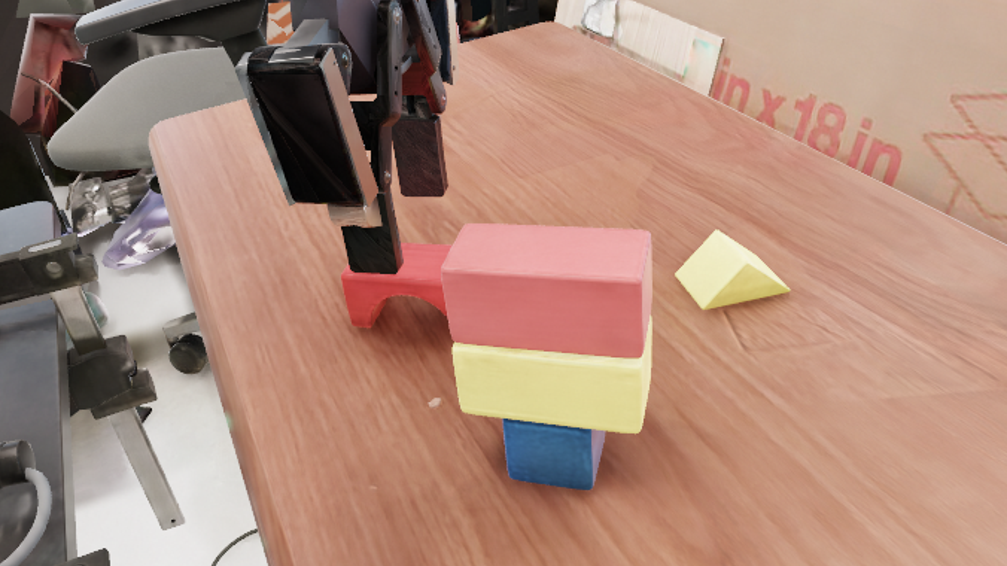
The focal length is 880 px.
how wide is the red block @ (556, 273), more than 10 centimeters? No
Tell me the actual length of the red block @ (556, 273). 6.3 centimeters
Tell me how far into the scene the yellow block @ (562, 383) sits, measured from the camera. 27.5 centimeters
